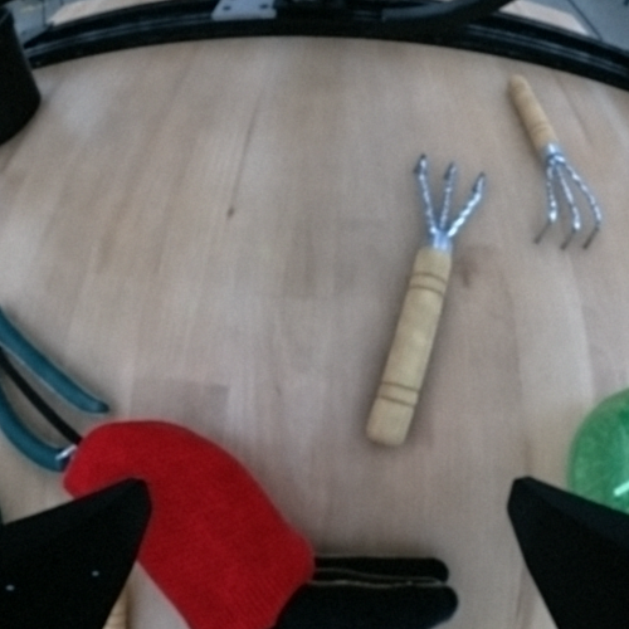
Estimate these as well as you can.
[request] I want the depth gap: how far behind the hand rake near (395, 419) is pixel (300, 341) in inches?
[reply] 1 inch.
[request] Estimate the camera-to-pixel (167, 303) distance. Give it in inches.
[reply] 7 inches.
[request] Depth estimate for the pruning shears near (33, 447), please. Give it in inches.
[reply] 6 inches.
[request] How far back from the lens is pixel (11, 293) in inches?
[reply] 7 inches.
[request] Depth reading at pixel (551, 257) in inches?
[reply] 7 inches.
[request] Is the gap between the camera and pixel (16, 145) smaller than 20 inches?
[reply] Yes.
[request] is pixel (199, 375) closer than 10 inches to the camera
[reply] Yes.
